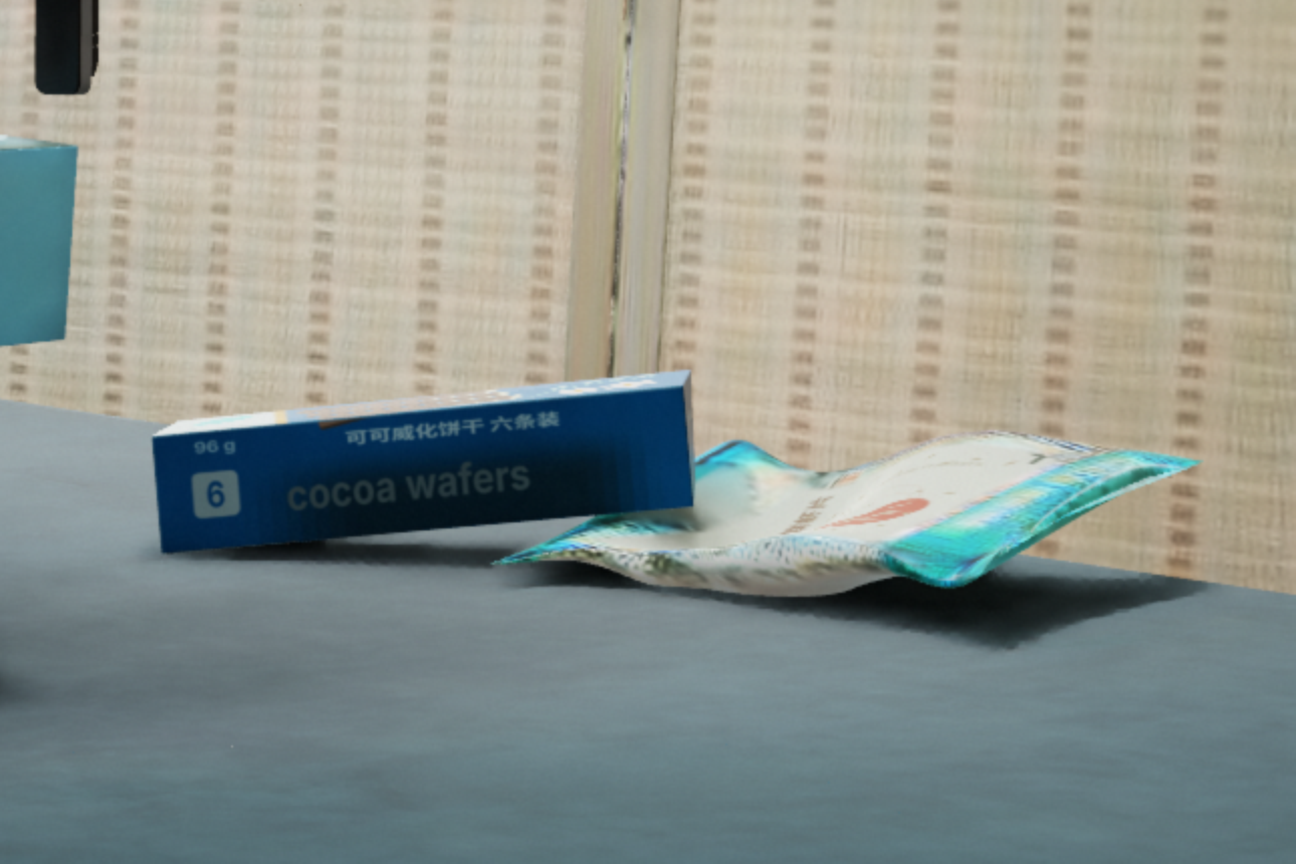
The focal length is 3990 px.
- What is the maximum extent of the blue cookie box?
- about 0.7 ft
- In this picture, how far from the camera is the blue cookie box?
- about 4.9 ft
